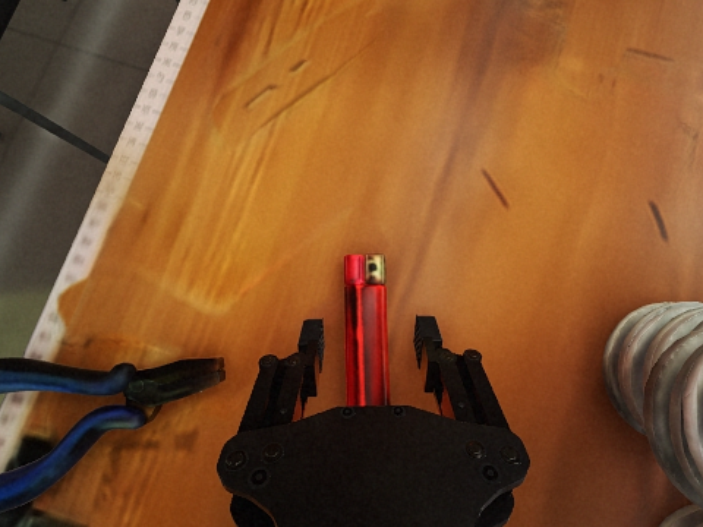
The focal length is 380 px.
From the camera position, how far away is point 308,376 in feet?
0.490

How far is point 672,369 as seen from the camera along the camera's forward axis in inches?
5.10

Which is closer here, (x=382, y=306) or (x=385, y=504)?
(x=385, y=504)

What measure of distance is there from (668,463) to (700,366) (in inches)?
1.53

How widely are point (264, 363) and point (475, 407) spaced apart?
0.273 feet

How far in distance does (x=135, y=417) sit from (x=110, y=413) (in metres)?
0.011

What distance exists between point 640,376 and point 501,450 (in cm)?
9.8

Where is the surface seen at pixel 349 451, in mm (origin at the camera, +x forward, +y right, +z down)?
(110, 0, 55)

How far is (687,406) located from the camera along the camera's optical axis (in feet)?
0.370

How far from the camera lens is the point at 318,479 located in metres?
0.104

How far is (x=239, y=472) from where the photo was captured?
0.349 ft

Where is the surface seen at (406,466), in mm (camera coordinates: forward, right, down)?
(106, 16, 57)

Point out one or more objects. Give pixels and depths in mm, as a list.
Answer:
- red lighter (359, 337): 179 mm
- blue handled pliers (2, 372): 177 mm

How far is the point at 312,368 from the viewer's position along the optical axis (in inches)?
5.78

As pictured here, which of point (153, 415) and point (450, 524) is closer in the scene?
point (450, 524)

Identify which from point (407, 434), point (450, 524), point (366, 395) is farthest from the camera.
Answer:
point (366, 395)

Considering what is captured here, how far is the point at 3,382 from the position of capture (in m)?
0.176

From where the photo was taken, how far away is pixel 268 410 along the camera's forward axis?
147 mm
